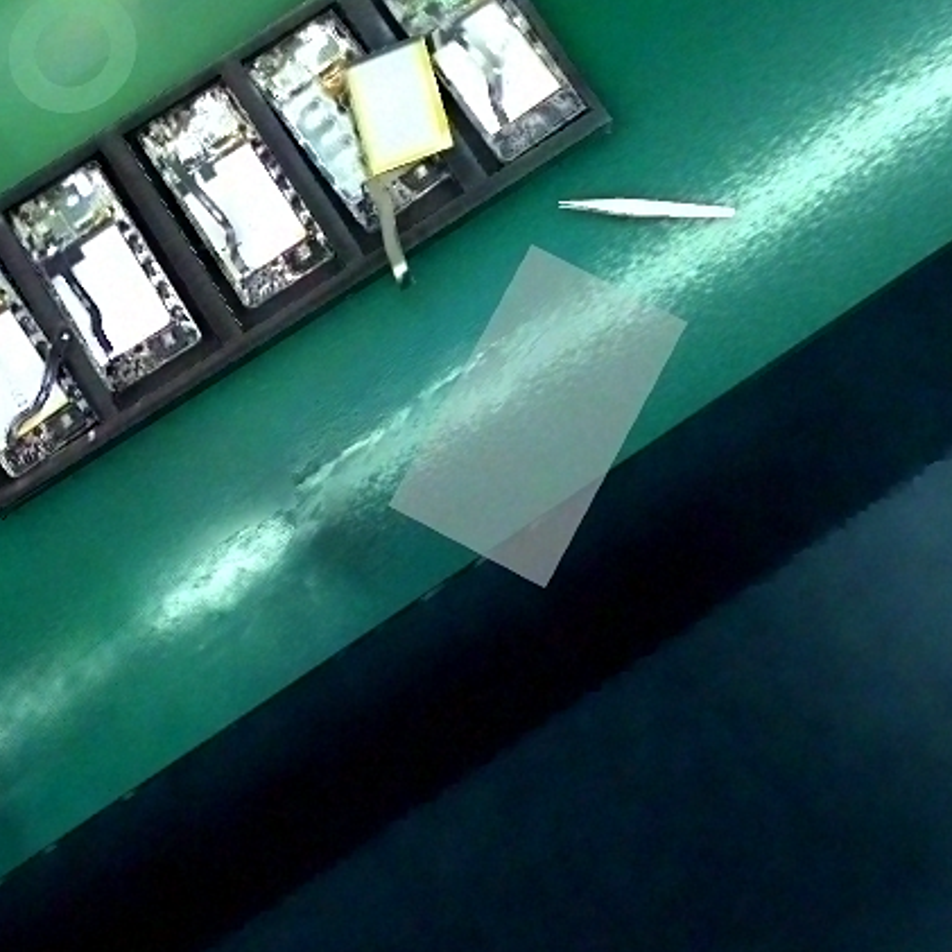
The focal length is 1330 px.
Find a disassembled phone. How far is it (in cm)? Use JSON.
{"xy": [308, 93], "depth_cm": 93.9}
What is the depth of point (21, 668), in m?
0.92
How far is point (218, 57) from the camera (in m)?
0.94
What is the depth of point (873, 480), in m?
1.60
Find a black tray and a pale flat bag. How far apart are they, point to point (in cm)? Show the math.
Black tray: pixel (118, 419), depth ≈ 91.3 cm
Pale flat bag: pixel (512, 473), depth ≈ 90.3 cm
Difference in the image plane ≈ 27.2 cm
Depth difference = 91.3 - 90.3 = 1.0 cm
Total distance = √(difference in the image plane² + depth difference²) = √(27.2² + 1.0²) = 27.2 cm
